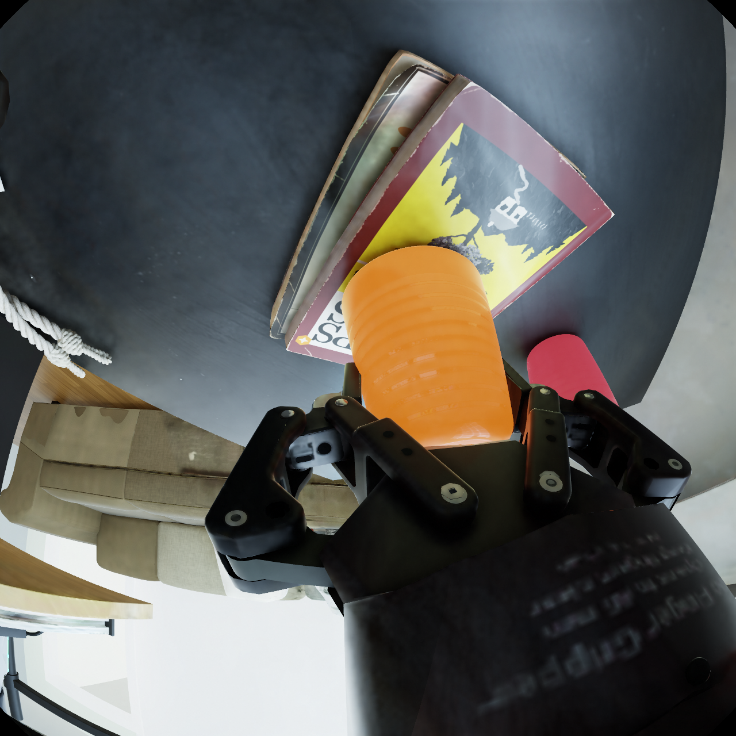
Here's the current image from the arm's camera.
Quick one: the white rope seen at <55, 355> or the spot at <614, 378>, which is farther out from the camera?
My answer is the spot at <614, 378>.
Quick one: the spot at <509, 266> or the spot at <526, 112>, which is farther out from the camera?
My answer is the spot at <509, 266>.
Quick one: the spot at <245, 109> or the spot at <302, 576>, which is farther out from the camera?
My answer is the spot at <245, 109>.
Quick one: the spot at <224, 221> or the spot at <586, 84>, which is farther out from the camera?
My answer is the spot at <224, 221>.
